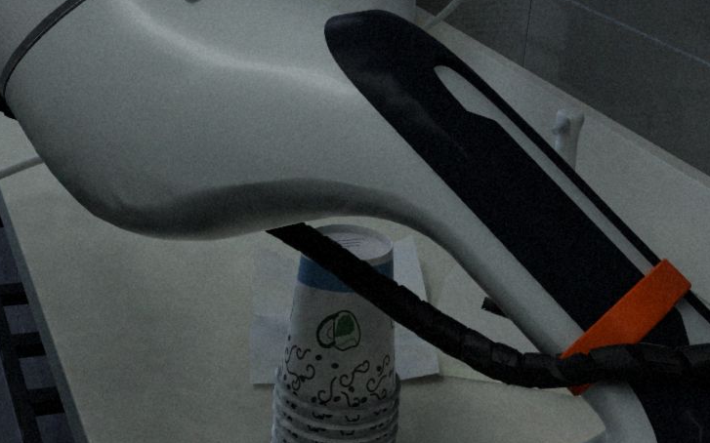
The image puts the spot at pixel column 684, row 146 at a depth of 124cm.
The image puts the spot at pixel column 246, row 160 at a depth of 41cm.
The image puts the spot at pixel column 584, row 308 at a depth of 38cm.
The image puts the spot at pixel column 33, row 250 at a depth of 119cm.
The image puts the spot at pixel column 96, row 367 at a depth of 100cm.
The image puts the spot at pixel column 236, row 199 at a depth of 42cm.
